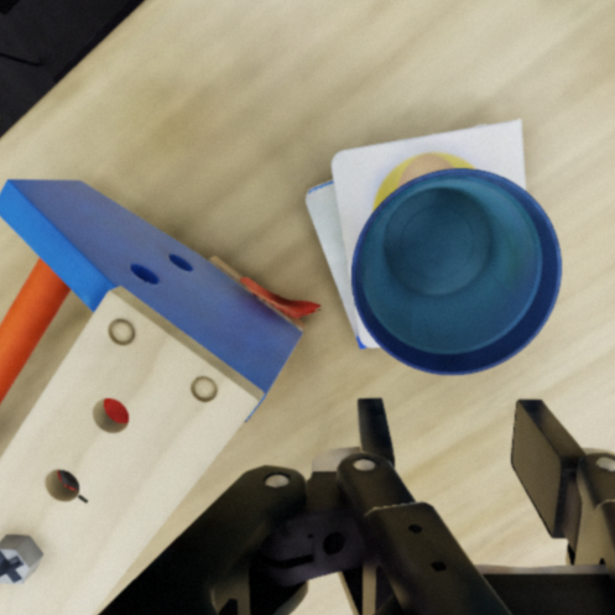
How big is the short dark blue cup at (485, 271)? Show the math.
Real size ≈ 7.5 cm
Edges: (351, 271), (561, 271)
Apparent size = 561 - 351 = 210 px
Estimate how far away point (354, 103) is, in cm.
30.2
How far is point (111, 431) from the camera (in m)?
0.233
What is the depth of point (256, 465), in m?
0.365
